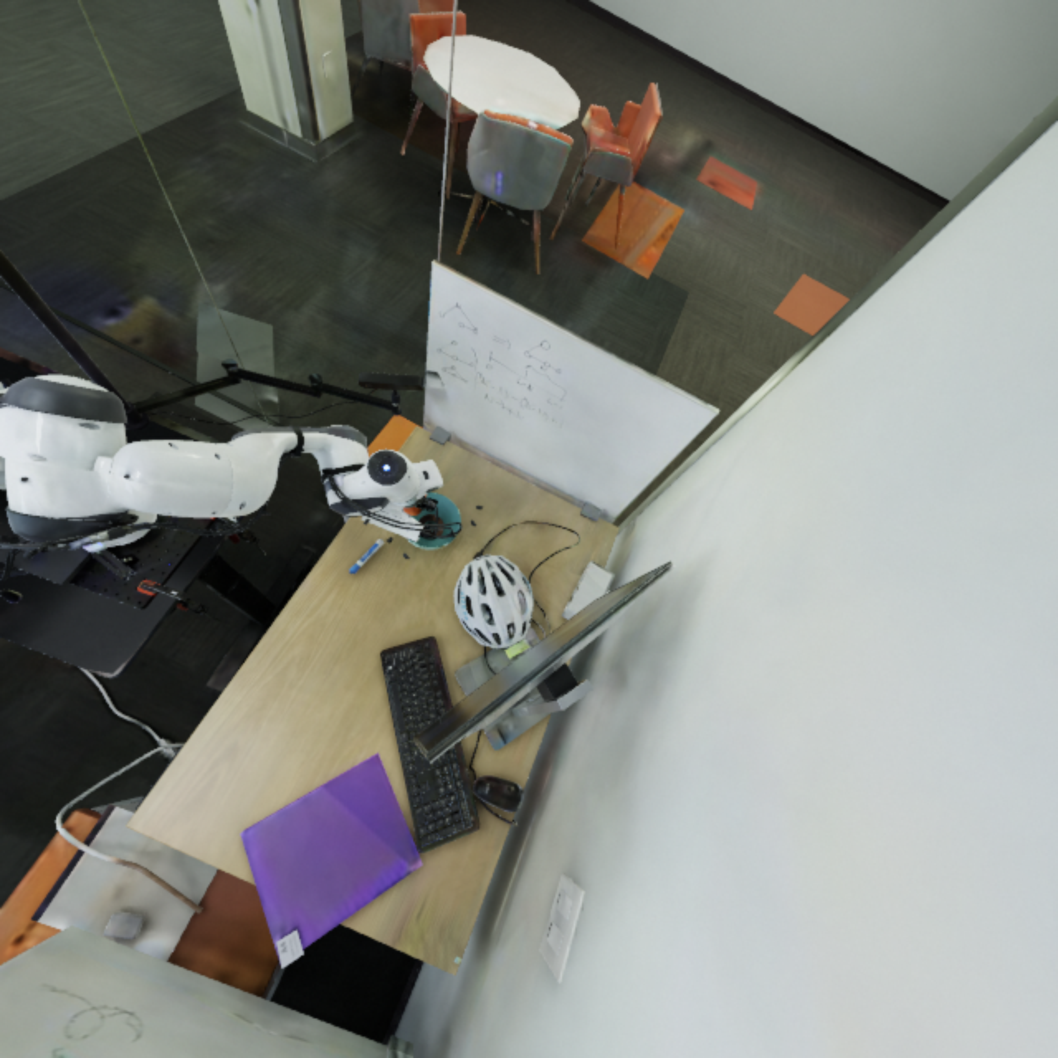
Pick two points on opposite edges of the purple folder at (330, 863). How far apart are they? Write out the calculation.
Actual span ≈ 25.5 cm
Edges: (294, 800), (358, 910)
Span in pixels = √((358 − 294)² + (910 − 800)²) = 127 px
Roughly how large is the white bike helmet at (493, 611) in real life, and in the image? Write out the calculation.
Actual span ≈ 24.0 cm
Edges: (493, 555), (493, 647)
Span in pixels = 647 − 555 = 92 px
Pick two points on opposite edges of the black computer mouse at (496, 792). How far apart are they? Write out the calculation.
Actual span ≈ 12.5 cm
Edges: (474, 785), (522, 800)
Span in pixels = √((522 − 474)² + (800 − 785)²) = 50 px
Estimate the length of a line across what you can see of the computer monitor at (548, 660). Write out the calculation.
Actual span ≈ 52.1 cm
Edges: (424, 756), (674, 564)
Span in pixels = √((674 − 424)² + (756 − 564)²) = 315 px
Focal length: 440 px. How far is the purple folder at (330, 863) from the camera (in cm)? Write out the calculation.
Distance = focal length × actual span / span in pixels = 440 × 25.5 / 127 = 88.3 cm
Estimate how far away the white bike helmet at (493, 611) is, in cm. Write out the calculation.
Distance = focal length × actual span / span in pixels = 440 × 24.0 / 92 = 114.8 cm
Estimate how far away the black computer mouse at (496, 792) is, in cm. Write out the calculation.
Distance = focal length × actual span / span in pixels = 440 × 12.5 / 50 = 110.0 cm
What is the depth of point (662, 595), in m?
1.028
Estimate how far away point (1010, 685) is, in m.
0.326
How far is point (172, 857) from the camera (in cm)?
102.5
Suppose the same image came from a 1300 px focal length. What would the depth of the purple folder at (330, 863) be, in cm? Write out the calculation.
Distance = focal length × actual span / span in pixels = 1300 × 25.5 / 127 = 261.0 cm
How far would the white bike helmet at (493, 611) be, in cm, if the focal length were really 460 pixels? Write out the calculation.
Distance = focal length × actual span / span in pixels = 460 × 24.0 / 92 = 120.0 cm
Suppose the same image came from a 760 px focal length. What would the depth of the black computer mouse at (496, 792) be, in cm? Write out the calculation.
Distance = focal length × actual span / span in pixels = 760 × 12.5 / 50 = 190.0 cm
